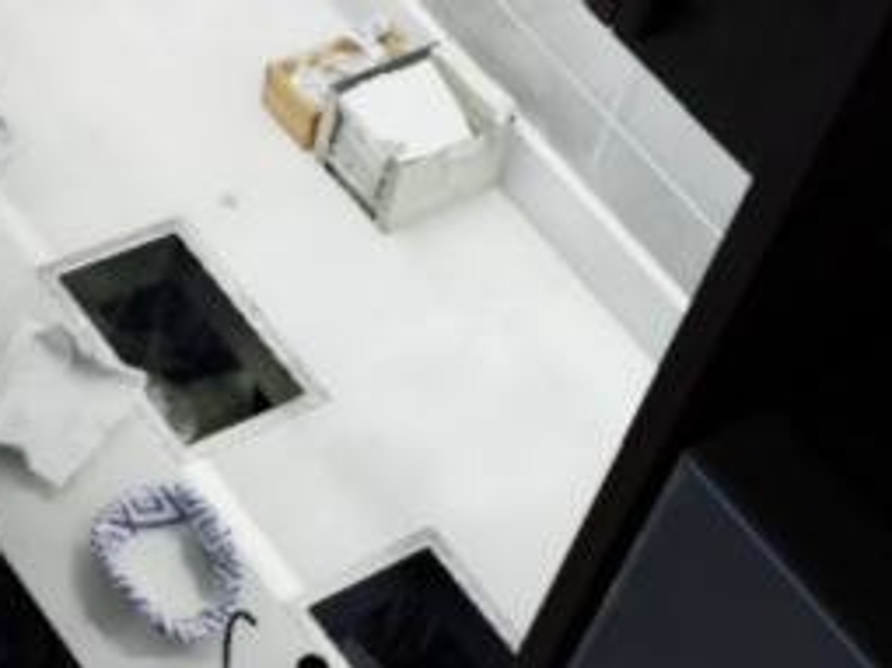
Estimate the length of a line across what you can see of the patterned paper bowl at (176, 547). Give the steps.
Real size ≈ 11.5 cm
Edge pixels: (128, 594), (220, 521)
Size in pixels = √((220 - 128)² + (594 - 521)²) = 117 px
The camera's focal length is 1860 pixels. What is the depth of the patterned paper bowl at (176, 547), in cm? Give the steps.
Distance = focal length · real size / size in pixels = 1860 · 11.5 / 117 = 182.8 cm
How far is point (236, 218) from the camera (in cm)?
205.6
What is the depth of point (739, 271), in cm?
78.0
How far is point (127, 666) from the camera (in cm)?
172.0
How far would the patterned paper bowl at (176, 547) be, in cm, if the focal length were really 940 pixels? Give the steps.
Distance = focal length · real size / size in pixels = 940 · 11.5 / 117 = 92.4 cm
